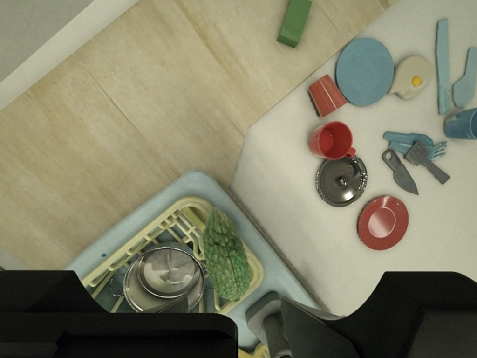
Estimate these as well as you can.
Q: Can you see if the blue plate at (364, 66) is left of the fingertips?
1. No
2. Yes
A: 1
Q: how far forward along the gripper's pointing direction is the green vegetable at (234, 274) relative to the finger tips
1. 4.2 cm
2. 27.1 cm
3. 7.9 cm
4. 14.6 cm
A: 1
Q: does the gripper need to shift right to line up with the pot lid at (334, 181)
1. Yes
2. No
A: 1
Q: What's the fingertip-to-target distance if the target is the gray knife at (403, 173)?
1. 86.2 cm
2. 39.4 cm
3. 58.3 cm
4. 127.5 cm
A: 2
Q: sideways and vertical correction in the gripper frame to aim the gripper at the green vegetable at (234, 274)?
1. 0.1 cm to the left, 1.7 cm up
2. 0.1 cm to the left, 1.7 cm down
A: 2
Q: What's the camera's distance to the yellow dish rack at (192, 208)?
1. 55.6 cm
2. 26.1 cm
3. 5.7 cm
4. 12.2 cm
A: 2
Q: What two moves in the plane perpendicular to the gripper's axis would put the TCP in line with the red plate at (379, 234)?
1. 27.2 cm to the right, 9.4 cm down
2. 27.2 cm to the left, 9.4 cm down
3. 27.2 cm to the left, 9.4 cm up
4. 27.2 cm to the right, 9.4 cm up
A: 1
